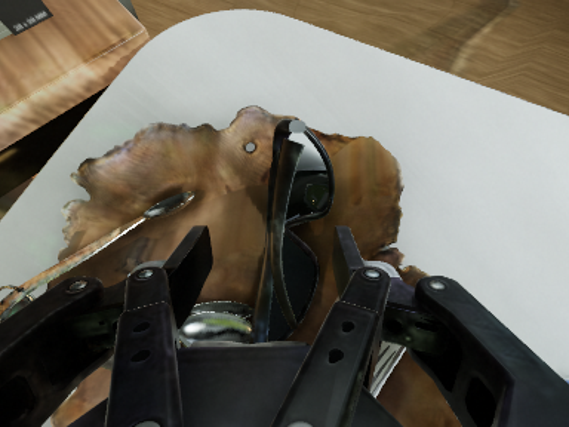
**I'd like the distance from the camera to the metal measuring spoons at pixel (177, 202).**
About 0.209 m

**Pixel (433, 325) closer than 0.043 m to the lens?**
No

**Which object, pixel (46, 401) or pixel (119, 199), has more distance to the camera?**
Pixel (119, 199)

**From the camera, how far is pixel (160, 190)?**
About 0.213 m

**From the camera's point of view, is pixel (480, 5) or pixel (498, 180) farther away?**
Pixel (480, 5)

